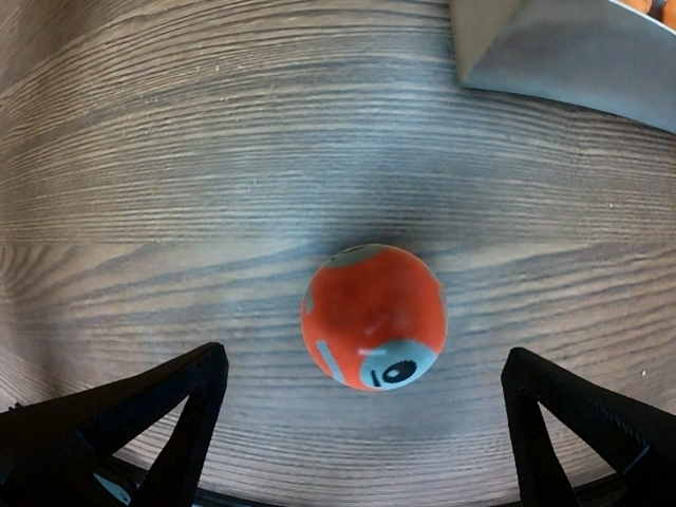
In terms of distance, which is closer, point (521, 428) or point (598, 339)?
point (521, 428)

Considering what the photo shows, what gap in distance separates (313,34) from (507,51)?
3.82 inches

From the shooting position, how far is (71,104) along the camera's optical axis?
0.517 feet

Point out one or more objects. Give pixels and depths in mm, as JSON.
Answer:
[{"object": "red ball", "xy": [369, 326], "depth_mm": 98}]

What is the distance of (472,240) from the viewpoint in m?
0.146

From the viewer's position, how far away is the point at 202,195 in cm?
15.7

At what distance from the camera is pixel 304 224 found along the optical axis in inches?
6.05

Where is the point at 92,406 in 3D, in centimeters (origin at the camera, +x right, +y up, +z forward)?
(-4.8, -3.0, 4.5)

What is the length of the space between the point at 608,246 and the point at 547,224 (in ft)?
0.157

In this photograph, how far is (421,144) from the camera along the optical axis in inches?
5.56

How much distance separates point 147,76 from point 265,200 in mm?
114

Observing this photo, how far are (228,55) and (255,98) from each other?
33 mm

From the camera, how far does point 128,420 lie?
1.95 inches

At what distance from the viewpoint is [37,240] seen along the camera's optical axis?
180mm

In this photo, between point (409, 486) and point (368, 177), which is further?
point (409, 486)

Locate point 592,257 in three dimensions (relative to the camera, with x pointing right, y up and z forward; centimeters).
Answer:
(14.1, -0.2, 13.9)

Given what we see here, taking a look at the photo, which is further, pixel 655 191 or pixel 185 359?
pixel 655 191

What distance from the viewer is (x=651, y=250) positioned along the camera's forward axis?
0.132 m
